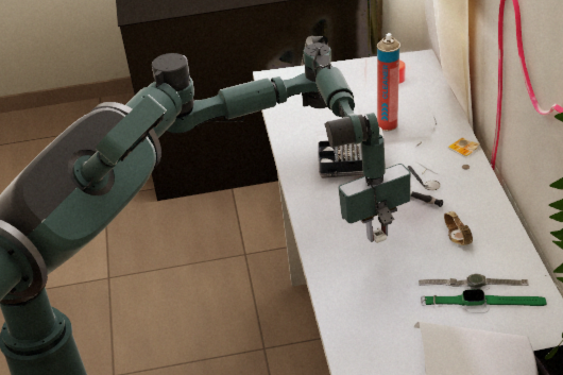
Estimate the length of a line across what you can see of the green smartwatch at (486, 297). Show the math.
Real size ~ 25.6 cm
Opposite edges: (420, 297), (544, 297)
Apparent size = 544 - 420 = 124 px
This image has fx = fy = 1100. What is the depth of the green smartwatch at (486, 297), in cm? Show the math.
Distance = focal length * real size / apparent size = 1100 * 25.6 / 124 = 227.1 cm
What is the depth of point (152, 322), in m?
3.400
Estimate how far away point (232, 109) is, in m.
2.356
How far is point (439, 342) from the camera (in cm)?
211.5
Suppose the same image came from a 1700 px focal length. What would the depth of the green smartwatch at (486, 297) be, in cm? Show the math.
Distance = focal length * real size / apparent size = 1700 * 25.6 / 124 = 351.0 cm
